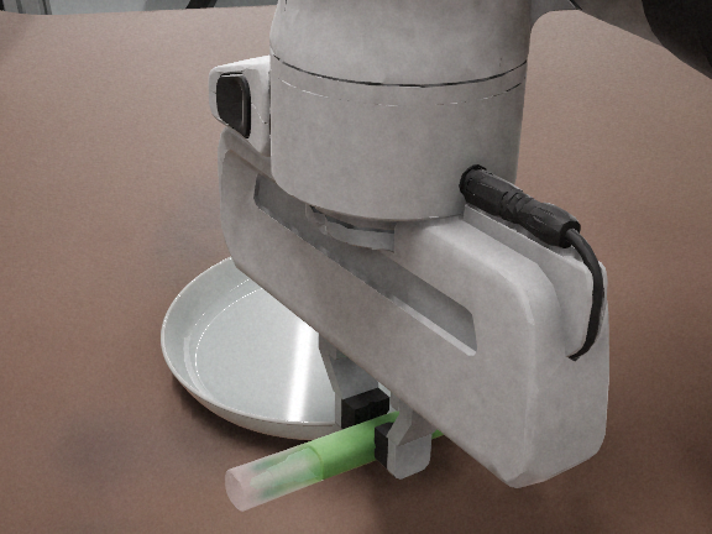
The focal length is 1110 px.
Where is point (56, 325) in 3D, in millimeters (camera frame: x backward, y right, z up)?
(-644, -175, -34)

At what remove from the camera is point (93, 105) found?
0.939m

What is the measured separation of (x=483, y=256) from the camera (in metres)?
0.344

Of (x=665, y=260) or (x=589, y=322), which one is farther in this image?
(x=665, y=260)

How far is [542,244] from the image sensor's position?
0.338 metres

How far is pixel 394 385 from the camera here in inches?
15.72

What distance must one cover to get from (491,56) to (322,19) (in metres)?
0.054

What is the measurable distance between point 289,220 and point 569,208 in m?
0.334

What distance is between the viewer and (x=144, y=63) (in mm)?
1021

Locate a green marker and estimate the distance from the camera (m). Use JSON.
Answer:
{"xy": [360, 436], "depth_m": 0.441}

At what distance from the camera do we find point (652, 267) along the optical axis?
2.173ft

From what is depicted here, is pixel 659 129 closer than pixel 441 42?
No

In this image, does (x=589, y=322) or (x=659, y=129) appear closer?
(x=589, y=322)

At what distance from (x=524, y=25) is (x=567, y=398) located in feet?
0.400

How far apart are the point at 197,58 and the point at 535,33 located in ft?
1.026

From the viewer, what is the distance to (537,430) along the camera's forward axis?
342 mm

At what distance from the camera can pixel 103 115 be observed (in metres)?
0.918

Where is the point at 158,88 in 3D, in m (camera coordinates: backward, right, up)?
(-0.964, -0.172, 0.156)
